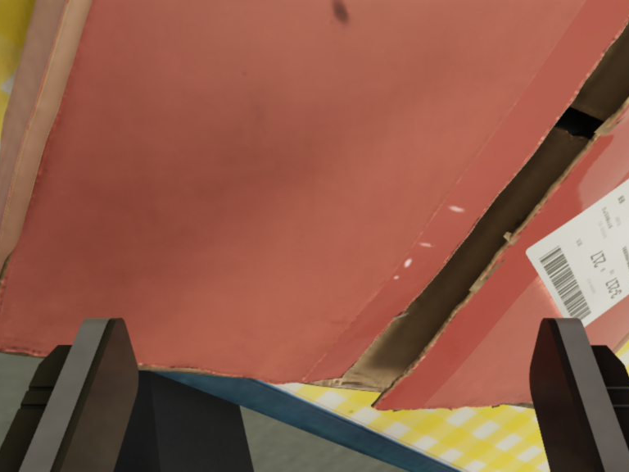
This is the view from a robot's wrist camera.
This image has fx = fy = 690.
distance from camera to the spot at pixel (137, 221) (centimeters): 23.9
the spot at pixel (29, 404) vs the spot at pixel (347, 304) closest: spot at pixel (29, 404)
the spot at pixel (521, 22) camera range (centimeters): 21.4
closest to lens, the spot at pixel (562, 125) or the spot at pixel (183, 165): spot at pixel (183, 165)
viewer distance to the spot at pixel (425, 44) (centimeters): 21.1
